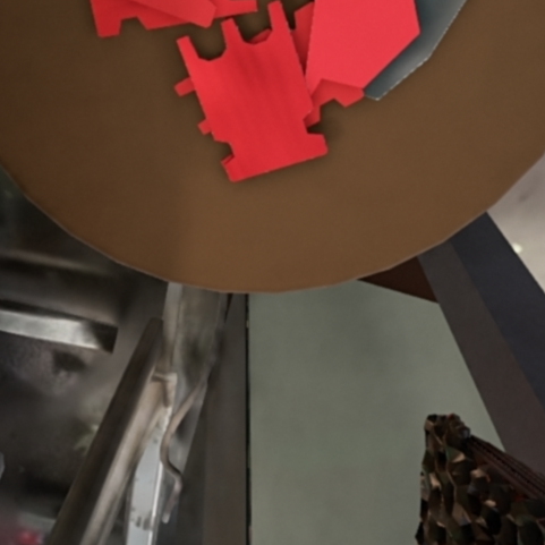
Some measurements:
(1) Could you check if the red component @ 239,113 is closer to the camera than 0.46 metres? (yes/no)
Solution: yes
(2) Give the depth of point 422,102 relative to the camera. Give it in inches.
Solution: approximately 13.2 inches
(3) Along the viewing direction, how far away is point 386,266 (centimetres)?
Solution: approximately 38.2 centimetres
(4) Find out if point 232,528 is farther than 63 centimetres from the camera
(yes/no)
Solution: no
